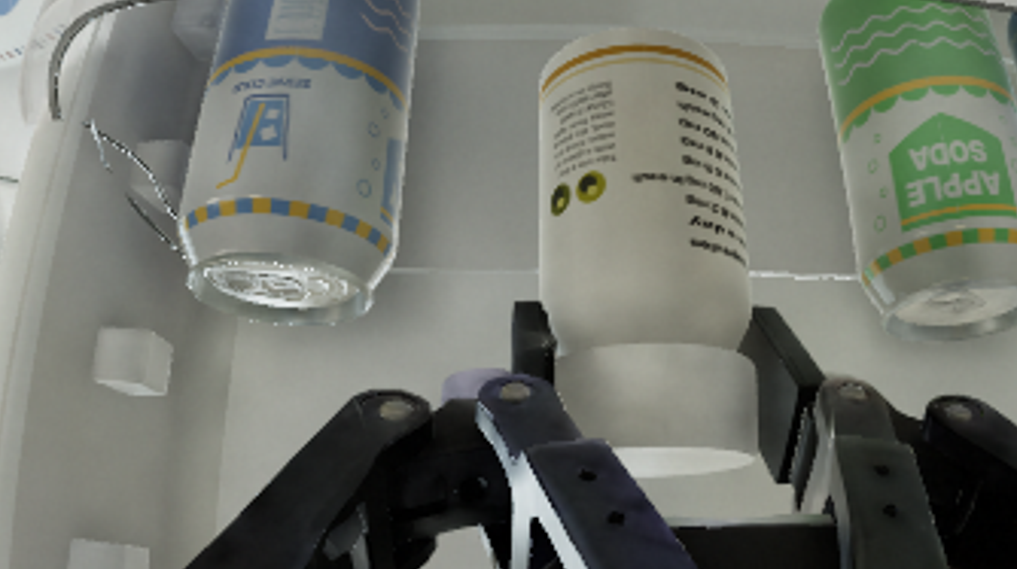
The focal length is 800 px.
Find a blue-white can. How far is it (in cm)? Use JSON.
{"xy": [290, 181], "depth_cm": 20.3}
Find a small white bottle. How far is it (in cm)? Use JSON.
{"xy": [659, 108], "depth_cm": 15.4}
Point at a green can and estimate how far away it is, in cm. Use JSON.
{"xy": [936, 123], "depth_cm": 20.6}
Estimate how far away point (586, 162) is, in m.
0.156
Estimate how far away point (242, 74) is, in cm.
21.5
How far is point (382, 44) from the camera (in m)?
0.229
